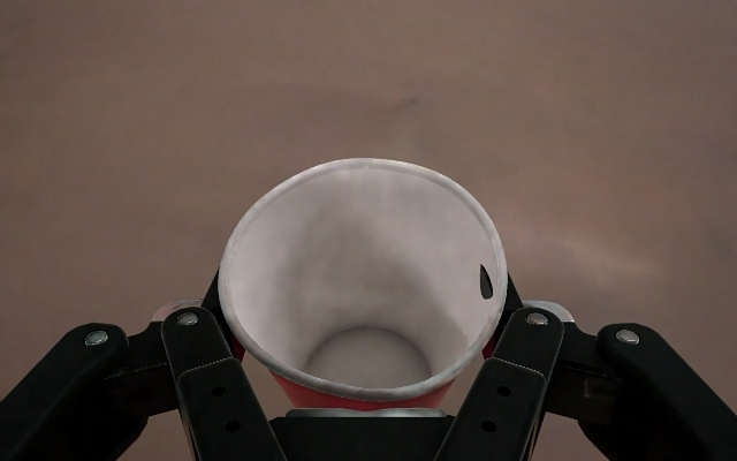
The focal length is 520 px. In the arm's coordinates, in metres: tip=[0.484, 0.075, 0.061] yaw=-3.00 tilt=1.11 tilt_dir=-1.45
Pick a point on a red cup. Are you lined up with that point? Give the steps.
Red cup: at (351, 304)
Going straight down, the gripper lands at: (360, 331)
Offset right in the image ≈ -0.004 m
Offset up in the image ≈ 0.005 m
Image right, in the arm's axes = (cos(yaw), sin(yaw)) = (cos(-3.00), sin(-3.00)) = (-0.990, -0.141)
Image up, in the arm's axes = (-sin(yaw), cos(yaw)) = (0.141, -0.990)
Move = offset right * image right + offset up * image up = -0.004 * (-0.990, -0.141) + 0.005 * (0.141, -0.990) = (0.005, -0.004) m
Goal = tip + move = (0.484, 0.075) + (0.005, -0.004) = (0.489, 0.071) m
Distance to move = sqrt(0.005^2 + (-0.004)^2) = 0.006 m
Lined up (within 0.02 m)? 0.006 < 0.02, so yes
